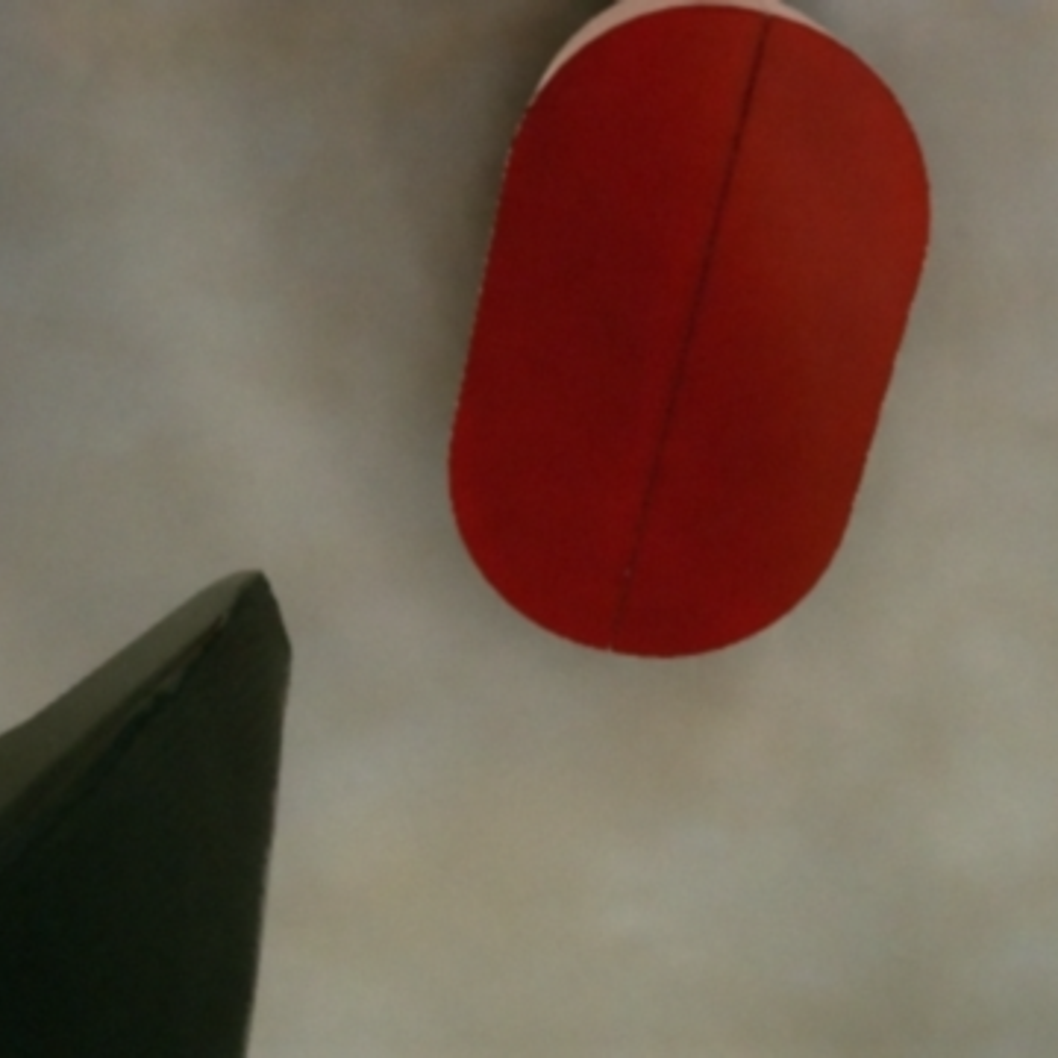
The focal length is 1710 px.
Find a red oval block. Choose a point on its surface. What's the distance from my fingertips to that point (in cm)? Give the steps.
Where the fingertips would meet: at (683, 536), depth ≈ 14.5 cm
Red oval block: at (689, 489), depth ≈ 16.6 cm
Ahead = object depth - fingertip depth = 16.6 - 14.5 = 2.1 cm
Right of the fingertips ≈ 0.0 cm
Down from the fingertips ≈ -0.4 cm
Distance = √(ahead² + right² + down²) = √(2.1² + 0.0² + (-0.4)²) = 2.1 cm
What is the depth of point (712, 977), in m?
0.225
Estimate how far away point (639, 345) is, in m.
0.161
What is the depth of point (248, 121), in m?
0.185
